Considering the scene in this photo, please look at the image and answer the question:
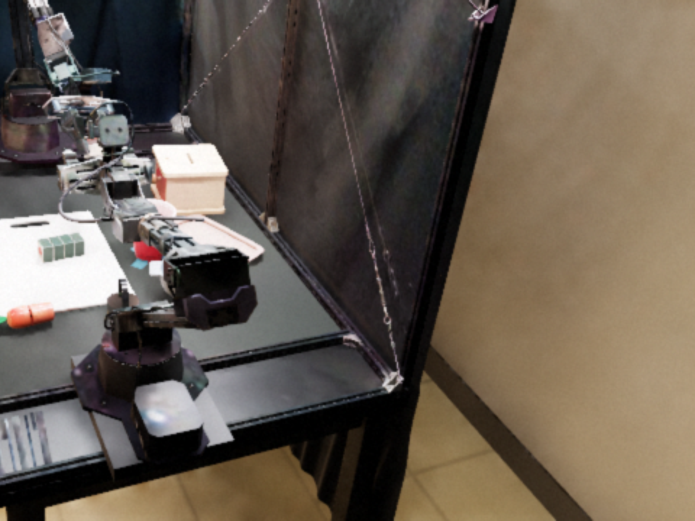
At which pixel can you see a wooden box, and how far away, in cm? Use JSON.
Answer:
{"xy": [190, 188], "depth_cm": 190.2}

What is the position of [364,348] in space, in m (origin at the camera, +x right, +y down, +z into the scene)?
(0.031, 0.164, 1.561)

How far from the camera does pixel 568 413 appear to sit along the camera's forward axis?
2.24m

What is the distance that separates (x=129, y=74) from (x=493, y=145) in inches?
40.03

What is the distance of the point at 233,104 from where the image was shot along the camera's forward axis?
6.675ft

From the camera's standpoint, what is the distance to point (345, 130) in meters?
1.57

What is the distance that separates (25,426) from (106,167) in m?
0.42

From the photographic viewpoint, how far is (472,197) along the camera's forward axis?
2481 millimetres

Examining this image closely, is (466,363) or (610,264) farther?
(466,363)

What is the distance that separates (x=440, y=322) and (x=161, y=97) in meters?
1.12

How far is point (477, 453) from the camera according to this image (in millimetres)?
2508

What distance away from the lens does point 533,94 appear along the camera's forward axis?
7.213ft

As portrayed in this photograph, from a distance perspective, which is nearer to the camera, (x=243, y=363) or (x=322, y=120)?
(x=243, y=363)

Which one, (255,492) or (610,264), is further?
(255,492)

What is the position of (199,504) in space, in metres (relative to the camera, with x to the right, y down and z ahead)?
(-0.388, 0.638, 2.178)

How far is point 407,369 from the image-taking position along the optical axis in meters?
1.45

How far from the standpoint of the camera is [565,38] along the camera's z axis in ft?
6.80

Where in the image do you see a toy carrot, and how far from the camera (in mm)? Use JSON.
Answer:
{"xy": [23, 317], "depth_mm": 1464}

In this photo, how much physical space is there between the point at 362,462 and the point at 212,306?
26.34 inches
